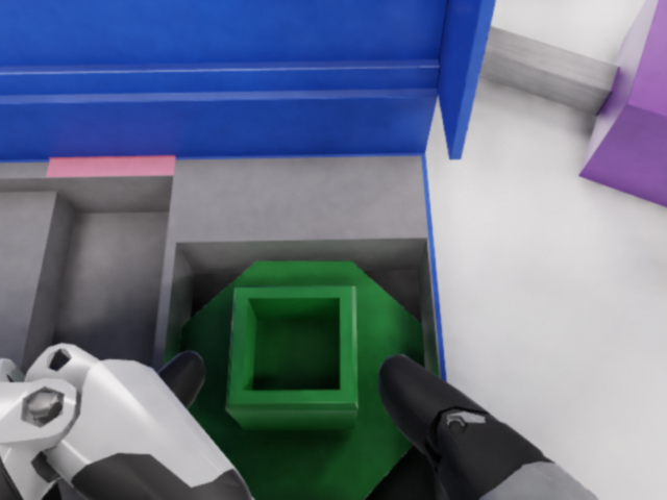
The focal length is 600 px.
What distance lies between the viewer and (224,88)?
163 mm

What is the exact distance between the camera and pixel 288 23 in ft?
0.496

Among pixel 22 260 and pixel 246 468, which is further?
pixel 22 260

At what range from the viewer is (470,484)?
0.113m

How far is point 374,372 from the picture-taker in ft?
0.553

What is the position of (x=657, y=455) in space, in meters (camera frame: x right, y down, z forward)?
(0.103, 0.065, 0.189)

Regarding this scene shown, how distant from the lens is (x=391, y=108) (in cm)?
16.8

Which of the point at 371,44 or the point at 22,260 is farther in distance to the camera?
the point at 22,260

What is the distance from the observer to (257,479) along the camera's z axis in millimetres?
157

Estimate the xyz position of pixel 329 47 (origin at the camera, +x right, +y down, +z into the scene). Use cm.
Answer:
(-0.1, -5.3, 15.7)

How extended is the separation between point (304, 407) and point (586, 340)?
11.7 centimetres

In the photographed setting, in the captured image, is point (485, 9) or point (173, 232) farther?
point (173, 232)

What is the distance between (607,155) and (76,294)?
7.40 inches

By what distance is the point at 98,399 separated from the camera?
0.207 feet

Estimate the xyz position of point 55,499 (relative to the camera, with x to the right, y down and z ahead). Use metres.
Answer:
(-0.034, 0.031, 0.075)

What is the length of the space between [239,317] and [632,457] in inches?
5.32

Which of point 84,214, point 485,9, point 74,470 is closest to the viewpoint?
point 74,470

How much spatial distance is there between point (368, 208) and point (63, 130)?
0.300 feet

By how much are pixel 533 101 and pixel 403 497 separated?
16.6cm

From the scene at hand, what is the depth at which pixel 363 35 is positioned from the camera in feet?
0.506

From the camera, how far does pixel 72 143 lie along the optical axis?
180 mm

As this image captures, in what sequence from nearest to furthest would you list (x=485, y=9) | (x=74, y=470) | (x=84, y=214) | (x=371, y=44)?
1. (x=74, y=470)
2. (x=485, y=9)
3. (x=371, y=44)
4. (x=84, y=214)

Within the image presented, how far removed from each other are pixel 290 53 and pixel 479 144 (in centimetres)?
10.8
